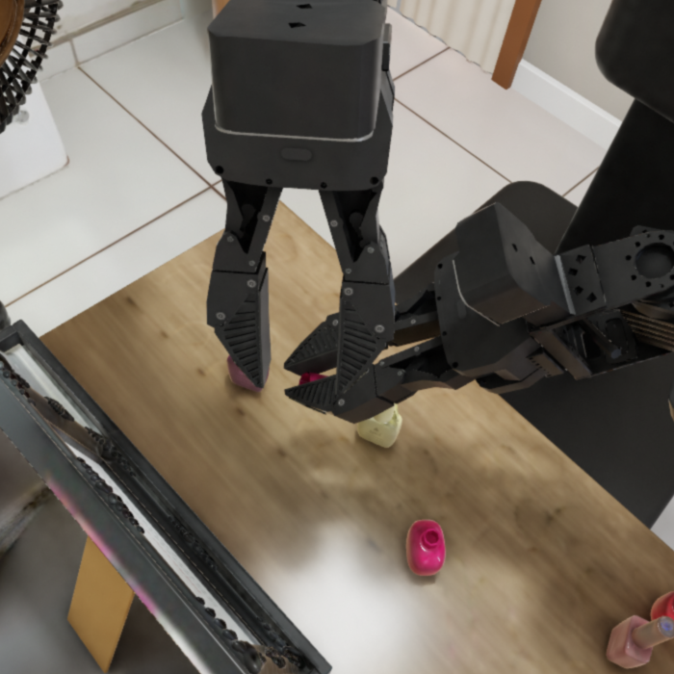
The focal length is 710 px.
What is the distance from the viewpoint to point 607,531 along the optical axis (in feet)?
1.995

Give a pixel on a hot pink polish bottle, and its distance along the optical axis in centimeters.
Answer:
(422, 557), 54.7 centimeters

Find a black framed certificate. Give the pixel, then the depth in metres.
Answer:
(187,588), 0.357 metres

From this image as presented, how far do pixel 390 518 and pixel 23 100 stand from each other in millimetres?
529

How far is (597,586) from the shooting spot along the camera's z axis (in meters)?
0.582

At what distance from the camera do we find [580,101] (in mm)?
1947

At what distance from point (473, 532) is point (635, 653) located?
0.146 metres

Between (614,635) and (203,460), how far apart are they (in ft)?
1.179

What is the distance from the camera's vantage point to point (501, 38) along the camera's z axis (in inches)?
79.18

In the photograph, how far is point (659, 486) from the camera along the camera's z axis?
108.4 cm

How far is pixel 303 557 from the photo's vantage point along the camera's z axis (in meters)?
0.576

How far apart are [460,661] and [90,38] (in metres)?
1.967

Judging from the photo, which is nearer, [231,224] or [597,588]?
[231,224]

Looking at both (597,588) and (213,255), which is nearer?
(597,588)

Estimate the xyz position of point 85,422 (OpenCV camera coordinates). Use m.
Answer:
(-0.213, 0.072, 0.599)

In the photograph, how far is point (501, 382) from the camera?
44.5cm

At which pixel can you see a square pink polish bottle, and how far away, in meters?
[628,645], 0.521 meters

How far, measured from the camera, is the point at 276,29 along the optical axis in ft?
0.634

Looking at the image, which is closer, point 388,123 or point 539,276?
point 388,123

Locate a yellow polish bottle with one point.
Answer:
(380, 434)

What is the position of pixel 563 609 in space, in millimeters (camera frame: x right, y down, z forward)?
(182, 218, 570)
